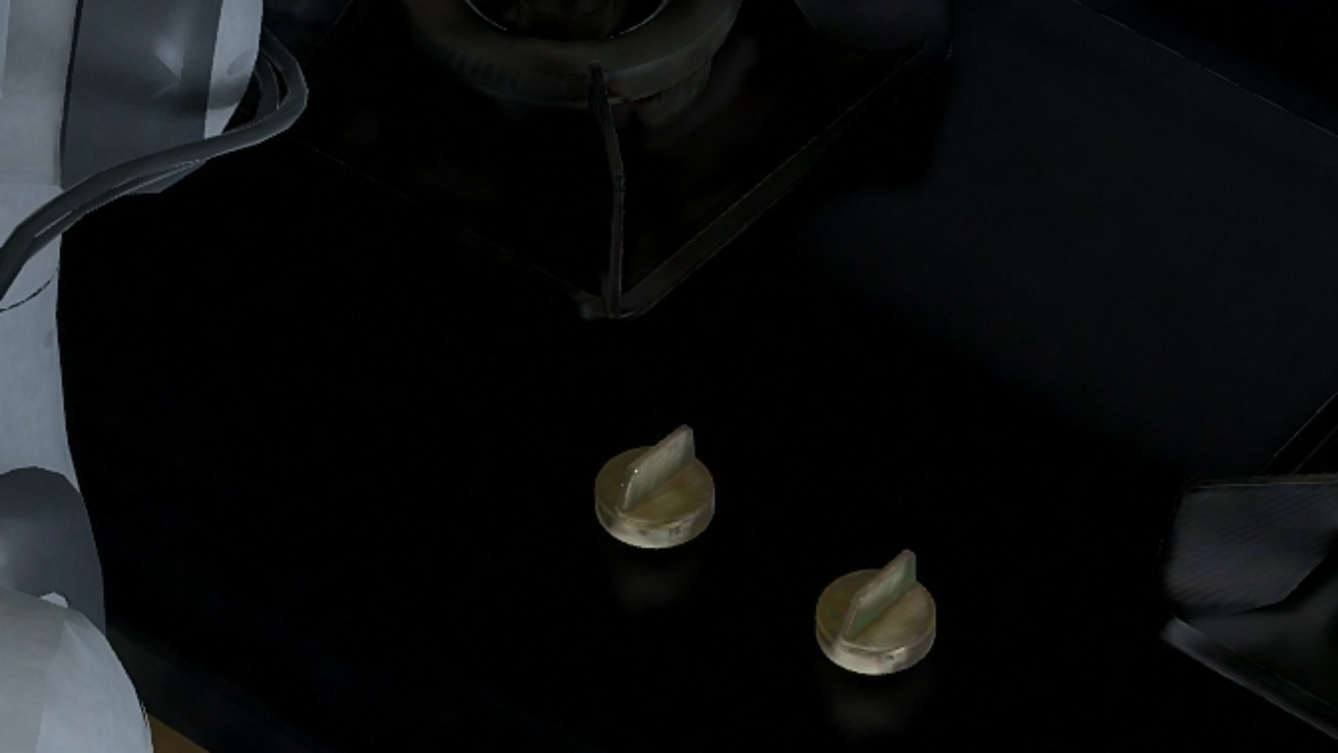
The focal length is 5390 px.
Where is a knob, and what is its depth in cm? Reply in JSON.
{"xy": [883, 612], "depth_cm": 180.6}
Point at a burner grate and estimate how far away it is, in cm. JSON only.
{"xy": [1275, 546], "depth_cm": 181.3}
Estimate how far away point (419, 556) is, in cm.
183.1
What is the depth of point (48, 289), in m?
1.649
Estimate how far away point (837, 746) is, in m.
1.788
